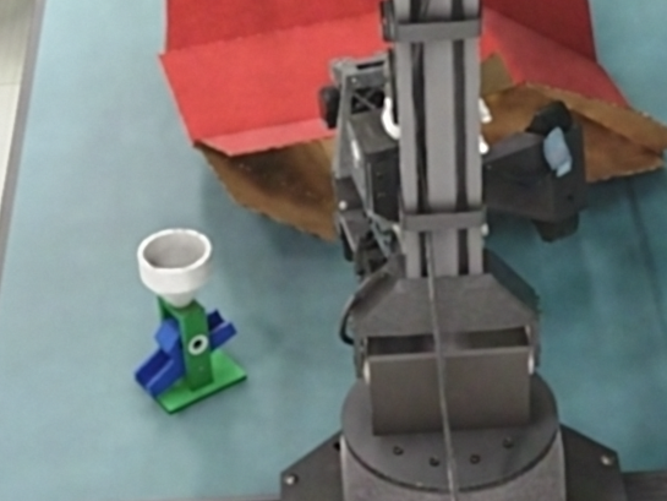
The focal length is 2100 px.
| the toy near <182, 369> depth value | 4.5ft. |
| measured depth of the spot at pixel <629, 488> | 4.2ft. |
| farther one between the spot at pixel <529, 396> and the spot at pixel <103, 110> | The spot at pixel <103, 110>. |
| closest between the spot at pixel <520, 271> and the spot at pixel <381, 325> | The spot at pixel <381, 325>. |
